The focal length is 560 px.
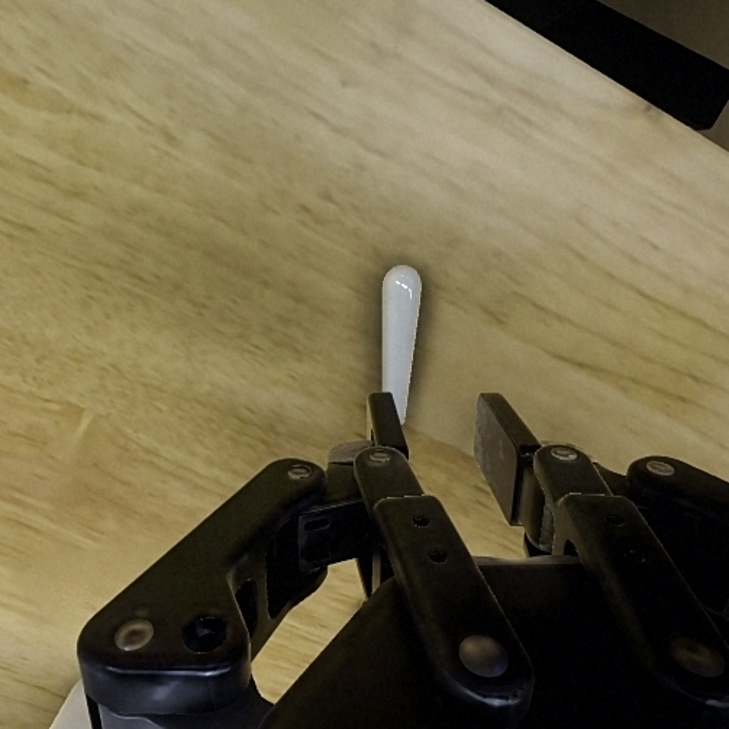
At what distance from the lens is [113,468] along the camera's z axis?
8.73 inches

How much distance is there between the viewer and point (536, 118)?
0.189 meters

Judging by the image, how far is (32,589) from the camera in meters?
0.239

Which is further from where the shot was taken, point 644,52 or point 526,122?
point 644,52

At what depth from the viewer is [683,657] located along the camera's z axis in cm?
7.1

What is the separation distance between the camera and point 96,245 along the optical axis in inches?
7.56

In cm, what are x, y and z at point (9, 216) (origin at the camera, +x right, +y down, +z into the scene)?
(-12.3, -5.1, 18.7)

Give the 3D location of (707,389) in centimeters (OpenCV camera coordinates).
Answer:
(13.3, 0.9, 22.8)

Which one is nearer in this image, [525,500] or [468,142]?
[525,500]

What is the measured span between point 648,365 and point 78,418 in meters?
0.221

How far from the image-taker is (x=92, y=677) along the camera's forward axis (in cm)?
7.3

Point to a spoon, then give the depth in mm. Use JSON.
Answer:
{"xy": [394, 284], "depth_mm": 192}

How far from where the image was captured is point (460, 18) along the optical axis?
17.8cm

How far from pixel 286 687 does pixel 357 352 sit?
171 millimetres

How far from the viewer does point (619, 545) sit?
9.1 centimetres

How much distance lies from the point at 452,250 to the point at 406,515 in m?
0.127

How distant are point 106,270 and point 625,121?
0.185m
